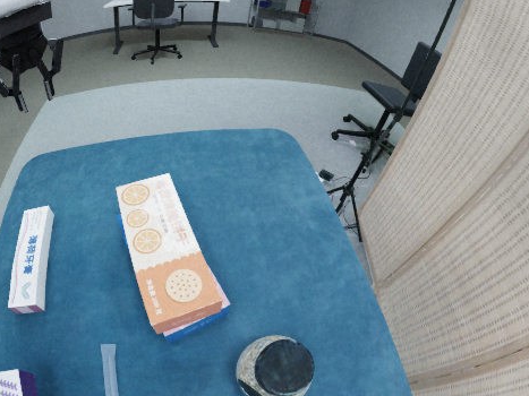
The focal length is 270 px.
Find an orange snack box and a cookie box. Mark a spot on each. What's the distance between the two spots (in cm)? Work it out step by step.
Orange snack box: at (176, 301), depth ≈ 29.4 cm
Cookie box: at (201, 324), depth ≈ 34.4 cm
Gap across the image ≈ 4.8 cm
Depth gap = 34.4 − 29.4 = 5.0 cm
Distance = √(gap across the image² + depth gap²) = √(4.8² + 5.0²) = 6.9 cm
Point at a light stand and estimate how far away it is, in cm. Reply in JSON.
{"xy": [348, 190], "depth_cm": 128.1}
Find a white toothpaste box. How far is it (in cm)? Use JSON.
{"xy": [34, 263], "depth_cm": 34.1}
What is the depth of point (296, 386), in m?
0.255
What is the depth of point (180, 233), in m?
0.347
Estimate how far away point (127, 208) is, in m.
0.357
